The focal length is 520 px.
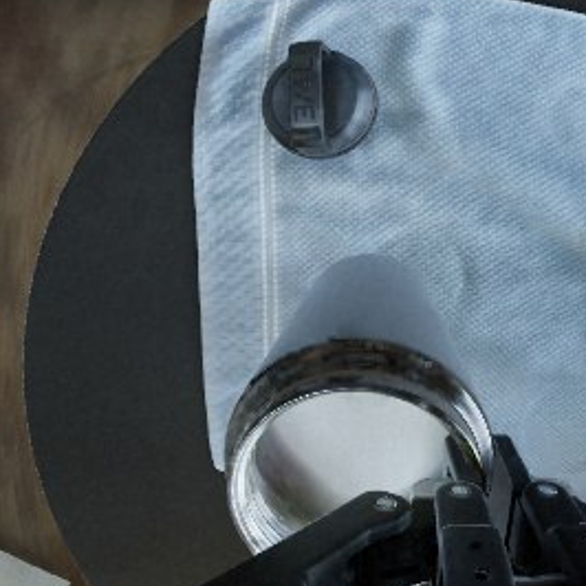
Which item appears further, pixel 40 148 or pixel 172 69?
pixel 40 148

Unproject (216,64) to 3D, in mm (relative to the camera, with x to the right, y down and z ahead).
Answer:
(-63, -177, 375)

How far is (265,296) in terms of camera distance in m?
0.410

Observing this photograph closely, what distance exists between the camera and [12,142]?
1.291 metres

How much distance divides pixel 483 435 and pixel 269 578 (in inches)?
3.23

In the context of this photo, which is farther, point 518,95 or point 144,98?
point 144,98

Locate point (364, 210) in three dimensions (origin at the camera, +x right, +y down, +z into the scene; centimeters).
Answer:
(5.1, -6.2, 37.9)

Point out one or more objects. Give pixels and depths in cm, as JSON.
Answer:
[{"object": "black lid", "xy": [302, 109], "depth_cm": 29.6}]

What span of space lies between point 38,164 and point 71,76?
0.246 m

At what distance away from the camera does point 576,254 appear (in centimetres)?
34.5

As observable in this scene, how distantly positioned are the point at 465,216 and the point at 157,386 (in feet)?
0.973

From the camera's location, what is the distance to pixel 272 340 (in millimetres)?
416

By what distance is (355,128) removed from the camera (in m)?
0.326

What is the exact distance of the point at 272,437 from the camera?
204 mm

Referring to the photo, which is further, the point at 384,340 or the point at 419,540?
the point at 384,340

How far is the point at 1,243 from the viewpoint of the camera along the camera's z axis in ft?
4.465

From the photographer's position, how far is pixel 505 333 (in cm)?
37.3

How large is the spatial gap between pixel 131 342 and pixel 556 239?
36.1 cm
